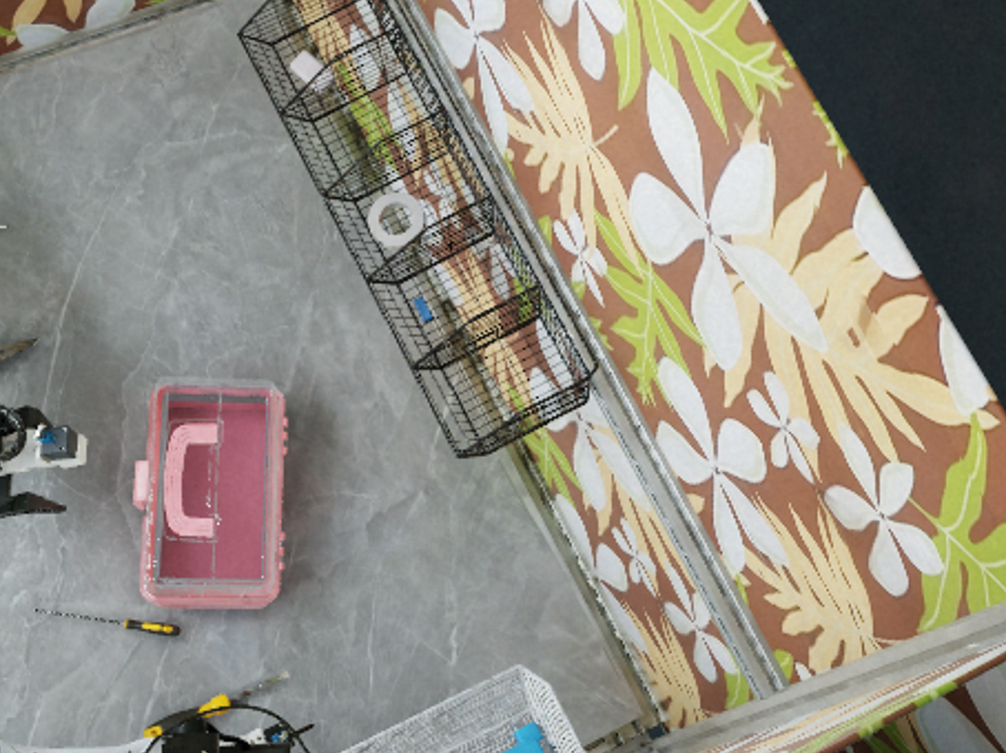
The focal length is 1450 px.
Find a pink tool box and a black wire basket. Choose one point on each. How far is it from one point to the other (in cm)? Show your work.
Pink tool box: pixel (220, 468), depth ≈ 165.5 cm
Black wire basket: pixel (559, 408), depth ≈ 153.1 cm
Gap across the image ≈ 38.7 cm
Depth gap = 165.5 − 153.1 = 12.4 cm
Total distance = √(gap across the image² + depth gap²) = √(38.7² + 12.4²) = 40.6 cm
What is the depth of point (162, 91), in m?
1.93
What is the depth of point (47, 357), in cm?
179.2
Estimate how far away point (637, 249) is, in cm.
132.5
